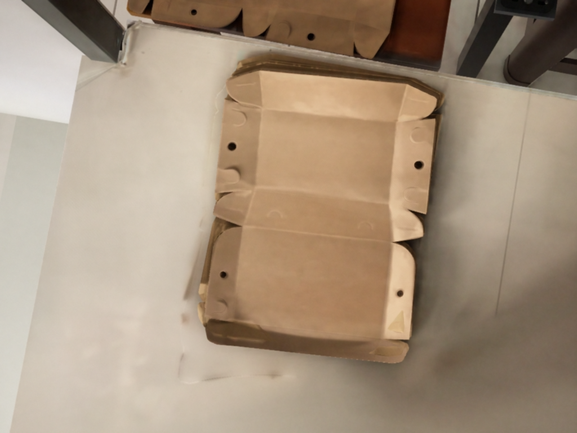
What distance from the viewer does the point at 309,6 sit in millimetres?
1198

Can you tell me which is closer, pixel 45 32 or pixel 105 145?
pixel 45 32

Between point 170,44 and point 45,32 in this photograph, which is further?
point 170,44

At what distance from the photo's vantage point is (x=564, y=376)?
110.7 cm

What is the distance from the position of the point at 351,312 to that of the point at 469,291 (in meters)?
0.155

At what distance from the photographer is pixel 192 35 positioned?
3.860 ft

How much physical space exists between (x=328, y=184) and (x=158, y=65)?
0.932 ft

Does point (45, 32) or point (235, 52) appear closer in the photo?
point (45, 32)

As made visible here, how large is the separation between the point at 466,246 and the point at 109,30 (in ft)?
1.775

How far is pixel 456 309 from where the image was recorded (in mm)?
1123

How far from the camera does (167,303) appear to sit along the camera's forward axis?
3.771 feet

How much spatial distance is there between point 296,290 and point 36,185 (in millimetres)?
1005

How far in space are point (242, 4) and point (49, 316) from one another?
49.9 centimetres

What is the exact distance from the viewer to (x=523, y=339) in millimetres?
1114

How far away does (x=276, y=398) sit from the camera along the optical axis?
1.129 meters

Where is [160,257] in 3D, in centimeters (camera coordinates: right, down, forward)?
(-17.0, 5.5, 115.5)

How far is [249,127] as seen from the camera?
114.2cm

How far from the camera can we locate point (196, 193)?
115.9 centimetres

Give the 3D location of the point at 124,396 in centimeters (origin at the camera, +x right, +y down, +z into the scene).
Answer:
(-21.6, 23.6, 114.3)

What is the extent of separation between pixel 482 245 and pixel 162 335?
1.425 ft

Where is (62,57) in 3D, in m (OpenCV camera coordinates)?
(-0.320, -0.224, 1.227)
